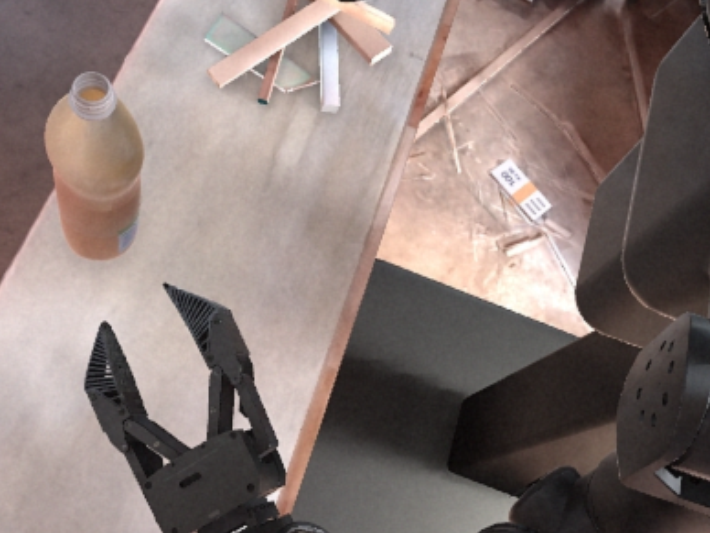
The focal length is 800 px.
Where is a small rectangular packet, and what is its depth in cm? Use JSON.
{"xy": [537, 204], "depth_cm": 218.6}
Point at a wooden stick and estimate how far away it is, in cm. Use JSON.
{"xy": [247, 57], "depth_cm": 101.5}
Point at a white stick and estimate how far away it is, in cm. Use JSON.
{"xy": [328, 79], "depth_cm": 104.9}
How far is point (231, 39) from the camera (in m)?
1.055
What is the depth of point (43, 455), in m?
0.815
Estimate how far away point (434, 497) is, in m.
1.486
